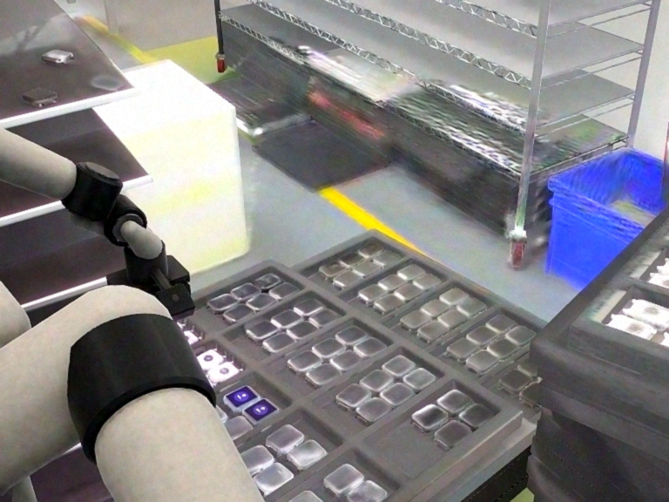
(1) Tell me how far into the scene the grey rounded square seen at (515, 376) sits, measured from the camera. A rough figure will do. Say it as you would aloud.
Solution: One hundred twenty-eight centimetres.
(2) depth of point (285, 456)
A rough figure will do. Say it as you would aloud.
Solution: One hundred twelve centimetres.
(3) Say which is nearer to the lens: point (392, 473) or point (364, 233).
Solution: Point (392, 473).
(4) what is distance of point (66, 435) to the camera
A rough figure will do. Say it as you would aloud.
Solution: Fifty-five centimetres.
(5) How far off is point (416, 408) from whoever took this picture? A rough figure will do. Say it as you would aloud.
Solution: One hundred nineteen centimetres.
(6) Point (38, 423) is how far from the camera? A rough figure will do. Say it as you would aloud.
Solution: Fifty-four centimetres.
